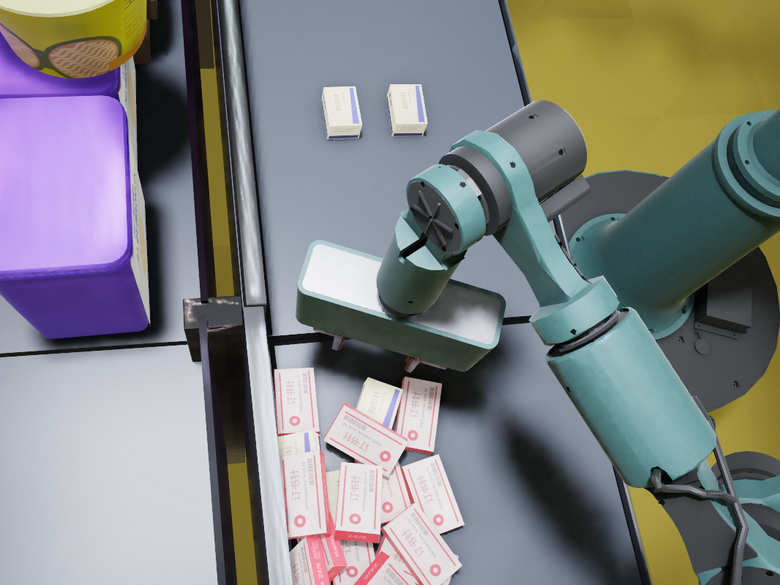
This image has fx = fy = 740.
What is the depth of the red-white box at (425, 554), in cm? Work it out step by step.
Actual size ≈ 6.9 cm
Endpoints: (397, 515), (444, 580)
Size in pixels = sqrt((444 - 397)^2 + (580 - 515)^2) = 80 px
Distance = focal length * actual size / size in pixels = 740 * 6.9 / 80 = 63.8 cm
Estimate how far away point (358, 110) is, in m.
0.821
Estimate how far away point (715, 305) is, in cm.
132.3
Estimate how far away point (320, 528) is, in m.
0.617
